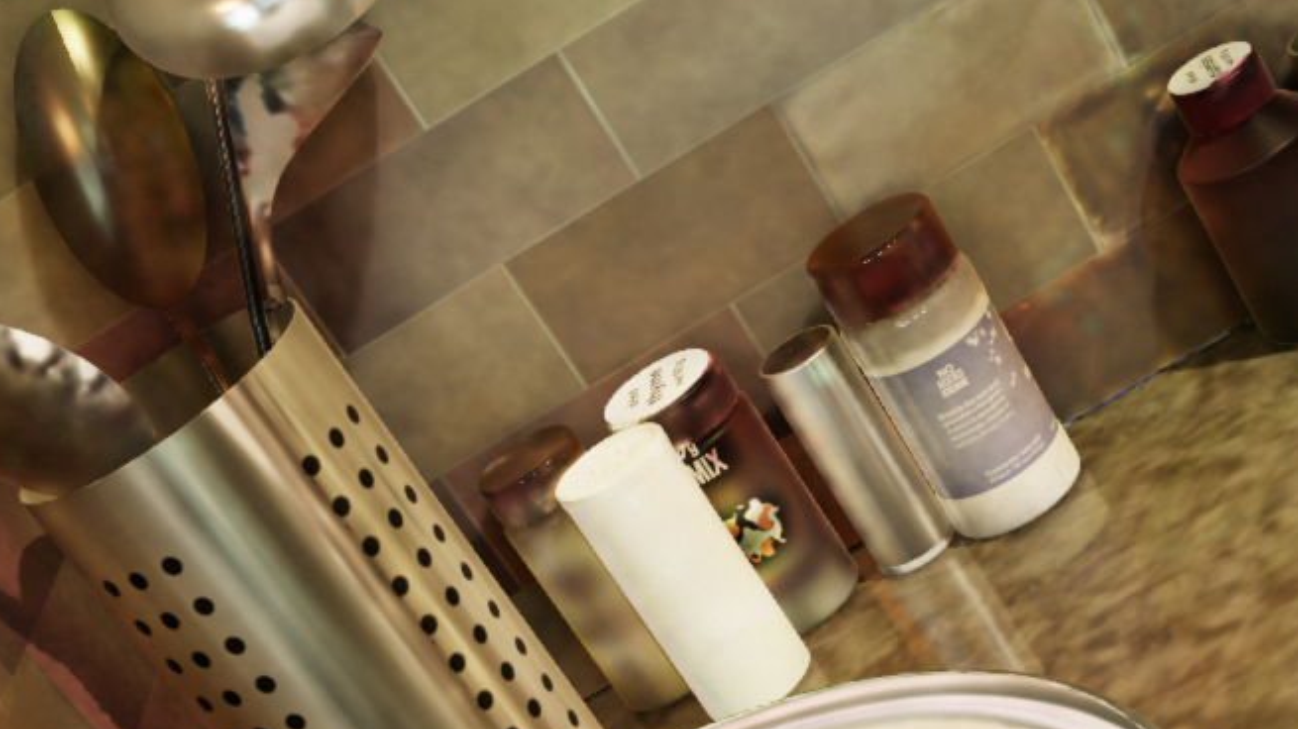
From the spice jar at (958,373) to the cooking spoon at (80,420) it is 259 mm.
Along the camera's viewing axis, the dark container at (1275,175) is 771 mm out.
The breadth of the spice jar at (958,373) is about 45 mm.
